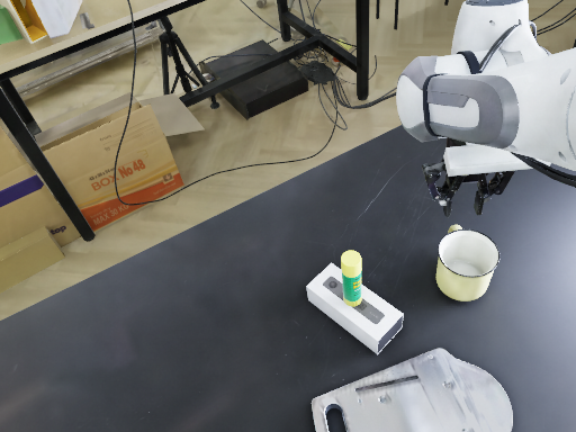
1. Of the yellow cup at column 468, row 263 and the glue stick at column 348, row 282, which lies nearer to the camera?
glue stick
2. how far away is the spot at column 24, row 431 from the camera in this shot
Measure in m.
0.815
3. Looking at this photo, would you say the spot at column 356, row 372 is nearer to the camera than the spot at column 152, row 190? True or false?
True.
